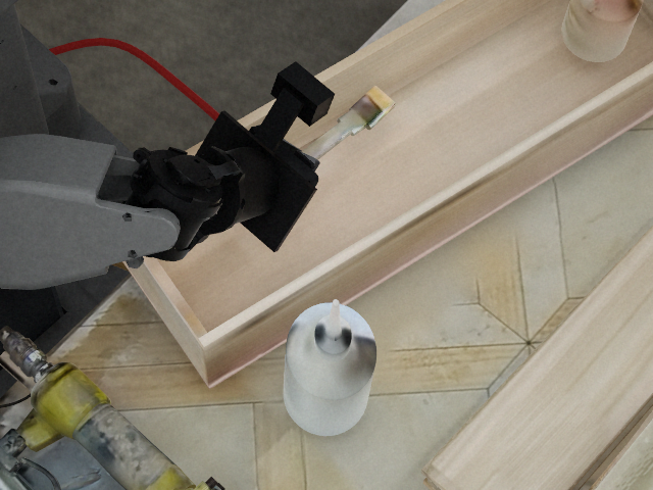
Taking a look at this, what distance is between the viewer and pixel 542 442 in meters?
1.44

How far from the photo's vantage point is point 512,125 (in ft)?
5.31

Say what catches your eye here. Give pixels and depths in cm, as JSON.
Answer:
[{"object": "brush", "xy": [361, 115], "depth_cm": 155.4}, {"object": "white glue bottle", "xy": [327, 395], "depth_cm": 139.5}]

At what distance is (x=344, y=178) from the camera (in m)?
1.59

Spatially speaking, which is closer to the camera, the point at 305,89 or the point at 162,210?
the point at 162,210

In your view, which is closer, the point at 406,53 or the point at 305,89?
the point at 305,89

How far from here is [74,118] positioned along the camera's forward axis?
6.753 ft

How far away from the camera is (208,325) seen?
1.53 metres

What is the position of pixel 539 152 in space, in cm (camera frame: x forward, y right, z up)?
(152.3, 18.1, 7.9)

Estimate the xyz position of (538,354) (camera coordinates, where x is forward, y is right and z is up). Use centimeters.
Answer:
(146.6, 17.4, -9.0)

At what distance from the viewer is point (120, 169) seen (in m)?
1.36

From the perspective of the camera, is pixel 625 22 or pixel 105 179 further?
pixel 625 22

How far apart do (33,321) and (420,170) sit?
1.839 ft

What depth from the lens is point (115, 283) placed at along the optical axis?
202.3 cm

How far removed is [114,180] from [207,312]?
8.13 inches

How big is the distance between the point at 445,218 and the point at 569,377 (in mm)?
173

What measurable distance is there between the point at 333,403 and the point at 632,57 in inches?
18.63

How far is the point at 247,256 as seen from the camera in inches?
61.41
